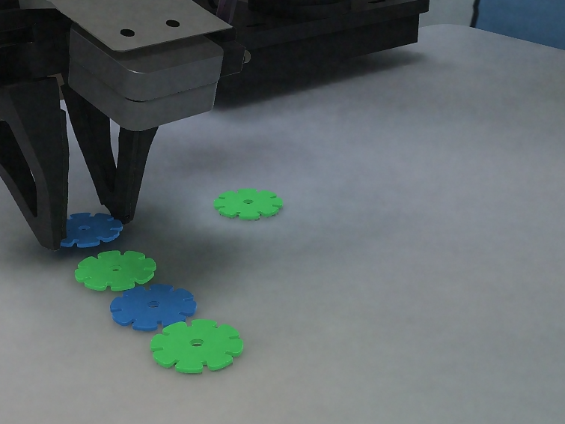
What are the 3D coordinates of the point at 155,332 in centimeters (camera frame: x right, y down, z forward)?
(-4.7, 4.5, 34.8)

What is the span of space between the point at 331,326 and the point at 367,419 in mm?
57

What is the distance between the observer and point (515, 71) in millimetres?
672

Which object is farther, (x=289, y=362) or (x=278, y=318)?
(x=278, y=318)

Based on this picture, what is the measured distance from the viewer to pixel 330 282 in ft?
1.26

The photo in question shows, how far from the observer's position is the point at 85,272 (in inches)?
15.20

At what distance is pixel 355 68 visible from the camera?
677mm

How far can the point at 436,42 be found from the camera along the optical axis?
0.75 meters

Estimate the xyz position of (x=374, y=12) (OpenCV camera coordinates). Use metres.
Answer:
(0.062, -0.135, 0.636)

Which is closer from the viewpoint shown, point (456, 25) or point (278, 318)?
point (278, 318)

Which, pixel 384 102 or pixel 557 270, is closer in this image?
pixel 557 270

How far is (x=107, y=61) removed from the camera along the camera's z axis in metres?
0.31

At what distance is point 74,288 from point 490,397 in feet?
0.56

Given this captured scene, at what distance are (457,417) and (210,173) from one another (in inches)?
9.01

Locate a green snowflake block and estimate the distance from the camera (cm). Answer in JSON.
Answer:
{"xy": [127, 272], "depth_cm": 38.6}

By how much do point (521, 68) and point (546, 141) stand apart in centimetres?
15.6

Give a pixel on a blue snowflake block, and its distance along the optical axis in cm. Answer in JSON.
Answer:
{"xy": [95, 228], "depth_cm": 41.5}

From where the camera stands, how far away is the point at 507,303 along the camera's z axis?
1.211 feet

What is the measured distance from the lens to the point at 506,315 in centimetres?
36.1
